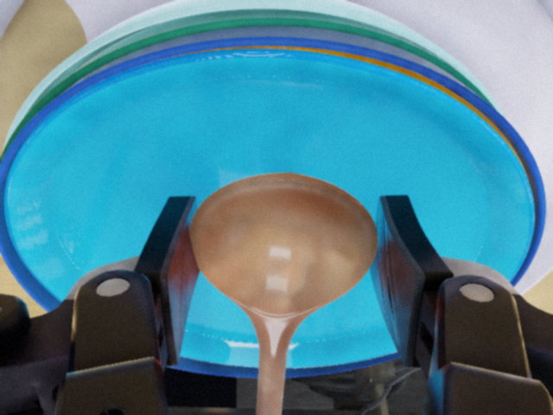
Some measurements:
Is it pixel (354, 78) or pixel (298, 341) that's farther from the camera?
Answer:
Pixel (298, 341).
Using depth, how far is the brown spoon located at (282, 256) from pixel (212, 366) in centimeters? A rough figure will do.
Answer:
13 centimeters.
From this vantage point, how far off is the brown spoon located at (282, 256) in centimeters? A rough figure will do.
Answer:
13 centimeters.
Checking: how far is pixel (268, 96) from my camera right now in centimeters? A rough figure will do.
Answer:
13 centimeters.
From where the camera is, is pixel (345, 59) the more distant one compared to pixel (63, 277)? Answer yes or no.
Answer:
No.
distance camera pixel (212, 366)
Use centimeters. A rough figure will do.
Answer:
24 centimeters.
Distance of pixel (257, 31) from camera < 26 centimeters? Answer yes or no.
Answer:
Yes.
